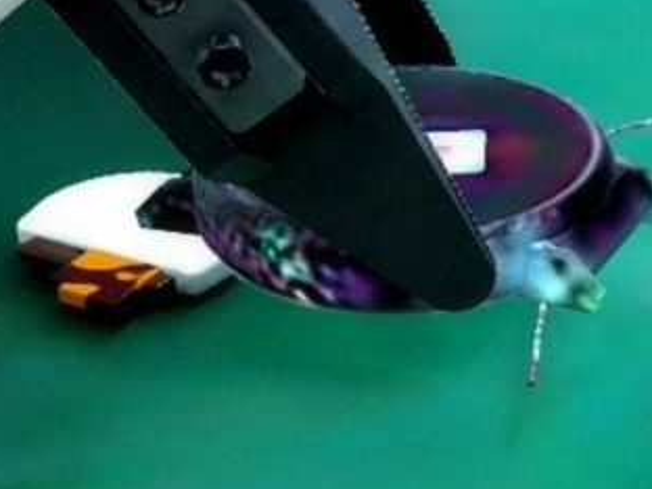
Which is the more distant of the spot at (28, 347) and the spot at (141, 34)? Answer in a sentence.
Comparing how far the spot at (28, 347) and the spot at (141, 34) are from the camera, the farther is the spot at (28, 347).
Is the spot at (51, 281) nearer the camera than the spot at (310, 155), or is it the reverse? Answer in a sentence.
Of the spot at (310, 155) and the spot at (51, 281), the one nearer the lens is the spot at (310, 155).
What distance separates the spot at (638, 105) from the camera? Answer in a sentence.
The z-distance from the camera to the spot at (638, 105) is 56.2 centimetres.
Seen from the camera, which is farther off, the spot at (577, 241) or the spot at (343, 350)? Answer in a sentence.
Between the spot at (577, 241) and the spot at (343, 350), the one lying at greater depth is the spot at (343, 350).
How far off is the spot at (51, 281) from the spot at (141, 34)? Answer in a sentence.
Going straight from the spot at (141, 34) to the spot at (51, 281) covers 16.3 centimetres.
